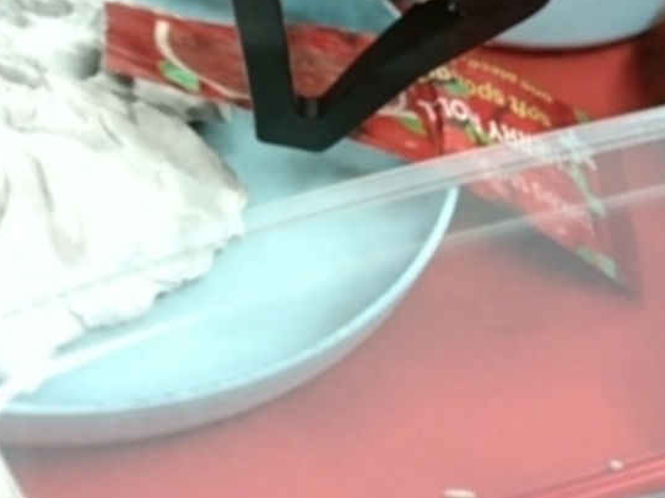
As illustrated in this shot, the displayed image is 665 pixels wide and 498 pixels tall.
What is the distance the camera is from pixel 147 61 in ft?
1.888

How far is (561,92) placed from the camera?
0.650 m

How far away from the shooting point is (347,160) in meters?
0.618

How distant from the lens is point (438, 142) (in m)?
0.589

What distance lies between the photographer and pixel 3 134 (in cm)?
55.4

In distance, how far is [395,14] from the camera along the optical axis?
2.058 feet

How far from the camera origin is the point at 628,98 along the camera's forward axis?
25.61 inches

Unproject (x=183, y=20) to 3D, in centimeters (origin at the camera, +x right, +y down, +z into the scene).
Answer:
(-3.3, -5.1, 59.6)

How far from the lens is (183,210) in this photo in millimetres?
578

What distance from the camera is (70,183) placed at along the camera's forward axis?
1.836ft
